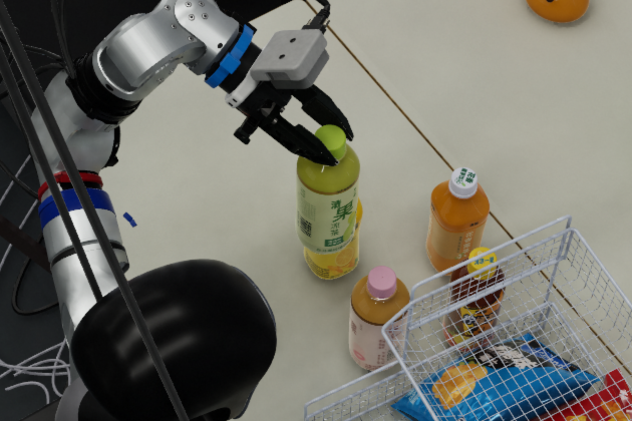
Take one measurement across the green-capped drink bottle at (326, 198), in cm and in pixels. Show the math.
Actual size ≈ 5.8 cm
Opposite edges: (296, 198), (357, 199)
Size in the image = sqrt((357 - 296)^2 + (199 - 198)^2) = 61 px
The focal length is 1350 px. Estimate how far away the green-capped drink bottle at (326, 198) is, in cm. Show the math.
Depth = focal length * actual size / size in the image = 1350 * 5.8 / 61 = 128.4 cm
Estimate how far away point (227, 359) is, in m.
0.939
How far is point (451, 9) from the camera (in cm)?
178.1
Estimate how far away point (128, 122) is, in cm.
166.8
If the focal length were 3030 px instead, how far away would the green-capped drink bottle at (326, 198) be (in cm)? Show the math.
Depth = focal length * actual size / size in the image = 3030 * 5.8 / 61 = 288.1 cm
